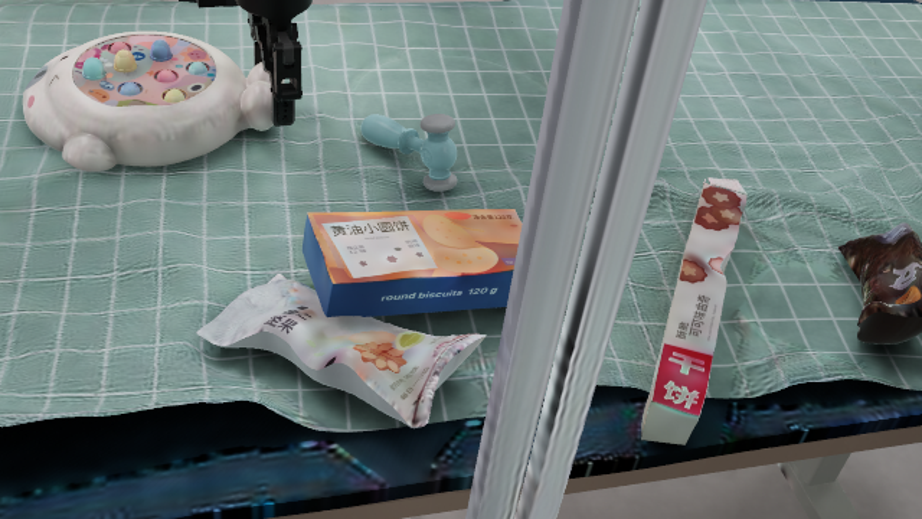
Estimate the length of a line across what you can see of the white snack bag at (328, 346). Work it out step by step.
Actual size ≈ 19.9 cm
Opposite edges: (220, 314), (444, 380)
Apparent size = √((444 - 220)² + (380 - 314)²) = 234 px
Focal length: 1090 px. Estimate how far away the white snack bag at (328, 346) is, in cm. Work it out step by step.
Distance = focal length · actual size / apparent size = 1090 · 19.9 / 234 = 92.7 cm
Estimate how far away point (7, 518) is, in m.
0.769
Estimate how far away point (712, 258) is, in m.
1.000
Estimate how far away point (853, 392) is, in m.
0.957
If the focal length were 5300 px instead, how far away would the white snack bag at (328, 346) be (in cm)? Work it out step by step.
Distance = focal length · actual size / apparent size = 5300 · 19.9 / 234 = 450.7 cm
